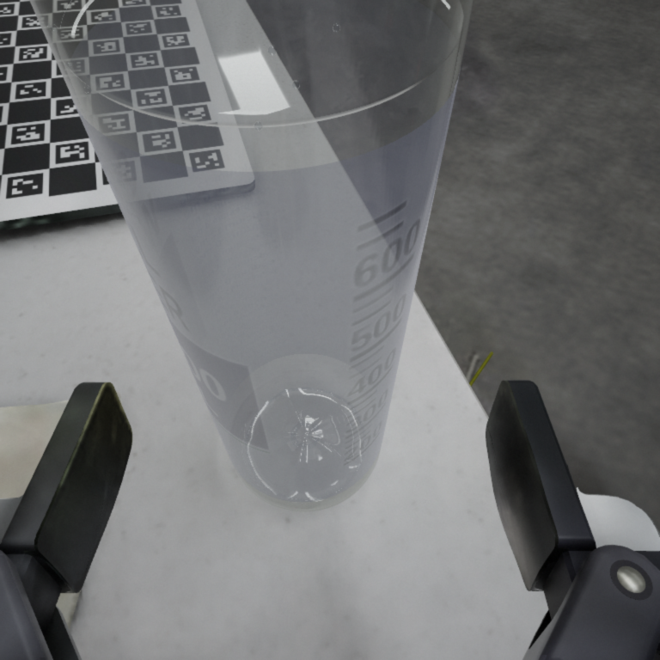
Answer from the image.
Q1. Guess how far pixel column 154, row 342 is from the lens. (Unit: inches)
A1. About 11.3 inches

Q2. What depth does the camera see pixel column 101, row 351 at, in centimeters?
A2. About 28.4 centimeters

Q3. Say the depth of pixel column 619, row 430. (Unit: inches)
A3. About 46.6 inches

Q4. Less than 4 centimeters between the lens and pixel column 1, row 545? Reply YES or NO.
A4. NO

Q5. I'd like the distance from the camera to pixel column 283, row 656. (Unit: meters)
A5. About 0.202 meters

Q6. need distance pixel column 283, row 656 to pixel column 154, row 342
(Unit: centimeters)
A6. About 16.9 centimeters

